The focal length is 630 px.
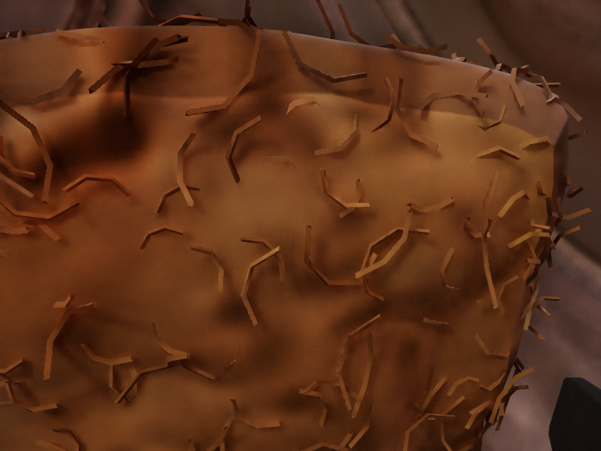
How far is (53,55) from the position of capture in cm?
6.8

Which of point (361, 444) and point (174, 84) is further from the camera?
point (361, 444)

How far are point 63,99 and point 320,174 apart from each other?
3.0cm

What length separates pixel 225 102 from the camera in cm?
7.0

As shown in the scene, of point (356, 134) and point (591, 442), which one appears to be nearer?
point (356, 134)

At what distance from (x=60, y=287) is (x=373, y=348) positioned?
0.135ft

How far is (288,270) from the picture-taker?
77 mm

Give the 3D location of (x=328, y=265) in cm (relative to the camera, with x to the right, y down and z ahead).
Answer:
(0.4, 0.5, 7.9)

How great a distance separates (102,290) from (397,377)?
4.3cm

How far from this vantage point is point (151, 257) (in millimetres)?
73

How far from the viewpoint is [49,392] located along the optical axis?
0.256 ft

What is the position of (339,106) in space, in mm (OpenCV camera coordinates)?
(5, -14, 75)

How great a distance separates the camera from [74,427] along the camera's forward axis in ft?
0.264

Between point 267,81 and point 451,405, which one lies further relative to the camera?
point 451,405

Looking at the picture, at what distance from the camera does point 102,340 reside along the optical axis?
76 millimetres

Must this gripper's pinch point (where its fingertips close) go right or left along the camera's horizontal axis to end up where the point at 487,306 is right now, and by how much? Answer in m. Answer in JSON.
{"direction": "right", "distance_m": 0.027}

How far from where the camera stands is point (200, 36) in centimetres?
7.2

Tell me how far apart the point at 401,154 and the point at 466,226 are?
0.041ft

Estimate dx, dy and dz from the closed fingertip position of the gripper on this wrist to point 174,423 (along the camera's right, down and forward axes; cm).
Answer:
(-1.8, -0.6, -3.3)

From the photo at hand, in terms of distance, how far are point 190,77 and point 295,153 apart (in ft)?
0.048

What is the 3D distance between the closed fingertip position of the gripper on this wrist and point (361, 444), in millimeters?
25

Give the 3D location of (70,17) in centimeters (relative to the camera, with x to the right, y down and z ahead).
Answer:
(-3.7, -3.4, 10.1)

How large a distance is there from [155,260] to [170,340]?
11 millimetres

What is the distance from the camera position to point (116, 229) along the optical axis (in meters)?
0.071
